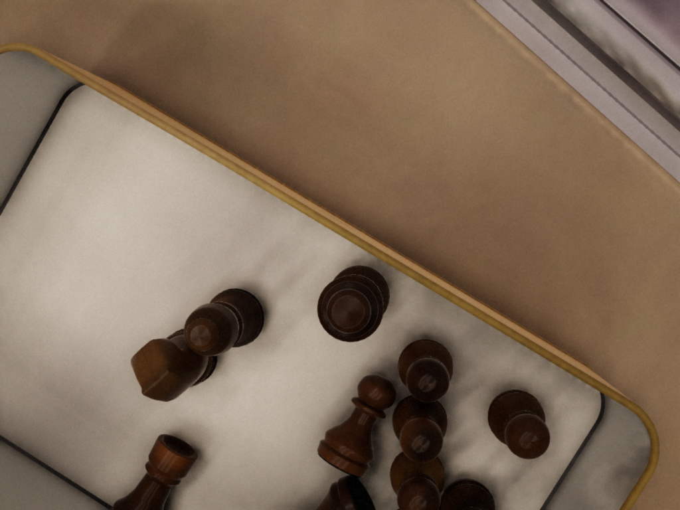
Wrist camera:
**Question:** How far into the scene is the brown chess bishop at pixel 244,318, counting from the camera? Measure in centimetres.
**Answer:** 21.2 cm

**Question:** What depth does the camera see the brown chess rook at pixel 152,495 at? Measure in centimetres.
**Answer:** 21.7 cm

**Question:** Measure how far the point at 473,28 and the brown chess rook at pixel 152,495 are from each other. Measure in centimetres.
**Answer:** 16.8 cm

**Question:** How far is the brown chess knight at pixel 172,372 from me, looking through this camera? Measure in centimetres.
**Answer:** 19.2 cm

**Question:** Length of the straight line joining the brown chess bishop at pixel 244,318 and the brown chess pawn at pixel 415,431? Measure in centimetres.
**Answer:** 5.8 cm

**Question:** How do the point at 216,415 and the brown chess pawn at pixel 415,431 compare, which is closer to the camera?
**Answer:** the brown chess pawn at pixel 415,431

